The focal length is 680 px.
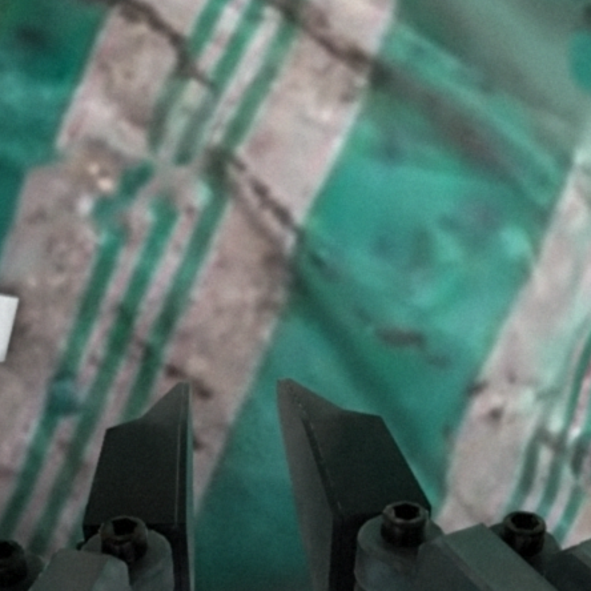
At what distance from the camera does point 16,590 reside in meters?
0.06

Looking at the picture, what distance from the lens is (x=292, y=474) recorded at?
117 millimetres

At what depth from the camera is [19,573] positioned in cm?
6.1

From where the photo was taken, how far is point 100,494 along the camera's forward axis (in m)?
0.08

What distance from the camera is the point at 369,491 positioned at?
3.29 inches

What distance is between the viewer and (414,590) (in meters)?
0.06

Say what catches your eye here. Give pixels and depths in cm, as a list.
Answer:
- small white cylinder (0, 314): 20.5 cm

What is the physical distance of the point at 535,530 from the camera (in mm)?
67

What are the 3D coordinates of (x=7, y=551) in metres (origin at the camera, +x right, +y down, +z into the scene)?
(-0.029, 0.027, 0.063)

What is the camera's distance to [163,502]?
80 mm
